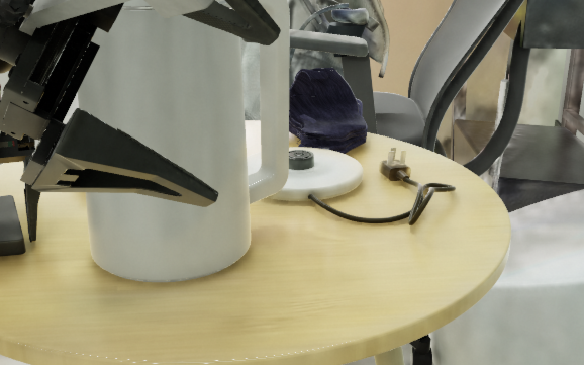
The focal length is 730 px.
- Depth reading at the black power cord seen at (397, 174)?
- 32.4 in.
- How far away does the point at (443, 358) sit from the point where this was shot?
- 62.4 in.
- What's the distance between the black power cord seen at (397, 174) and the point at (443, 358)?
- 34.7 in.
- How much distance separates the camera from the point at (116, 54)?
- 21.4 in.
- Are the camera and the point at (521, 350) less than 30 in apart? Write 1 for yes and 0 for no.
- 0
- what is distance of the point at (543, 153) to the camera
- 79.1 in.
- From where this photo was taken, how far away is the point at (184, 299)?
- 23.0 in.
